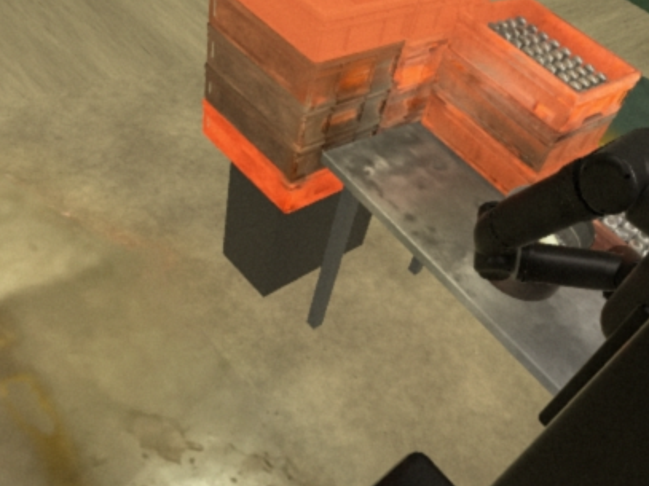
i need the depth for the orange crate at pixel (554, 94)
The depth of the orange crate at pixel (554, 94) is 1.36 m.
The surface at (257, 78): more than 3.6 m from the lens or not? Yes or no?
no
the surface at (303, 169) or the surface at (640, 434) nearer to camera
Comparing the surface at (303, 169) and the surface at (640, 434), the smaller distance from the camera belongs to the surface at (640, 434).
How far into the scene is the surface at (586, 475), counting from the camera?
Along the camera's viewing axis, the surface at (586, 475) is 0.61 m out.
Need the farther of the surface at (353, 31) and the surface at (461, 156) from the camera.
Comparing the surface at (461, 156) and the surface at (353, 31), the more distant object is the surface at (461, 156).
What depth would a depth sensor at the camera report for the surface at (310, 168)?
The distance from the camera to the surface at (310, 168) is 1.63 m.
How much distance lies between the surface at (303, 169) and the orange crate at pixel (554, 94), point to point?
The real-world distance between the surface at (303, 169) and the orange crate at pixel (554, 94) is approximately 0.65 m.
